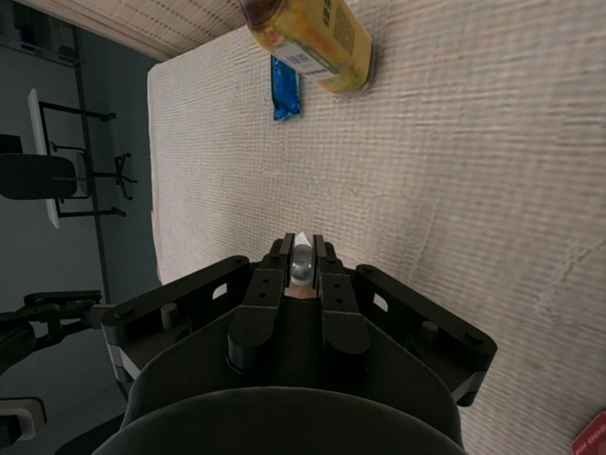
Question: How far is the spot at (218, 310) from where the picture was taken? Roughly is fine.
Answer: 4 inches

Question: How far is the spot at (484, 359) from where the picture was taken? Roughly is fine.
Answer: 3 inches

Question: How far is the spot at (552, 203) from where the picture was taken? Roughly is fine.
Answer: 8 inches

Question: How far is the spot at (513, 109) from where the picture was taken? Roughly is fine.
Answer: 8 inches

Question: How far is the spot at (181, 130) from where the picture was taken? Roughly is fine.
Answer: 24 inches

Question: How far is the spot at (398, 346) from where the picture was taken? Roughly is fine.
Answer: 3 inches

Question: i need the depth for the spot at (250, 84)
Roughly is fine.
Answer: 17 inches

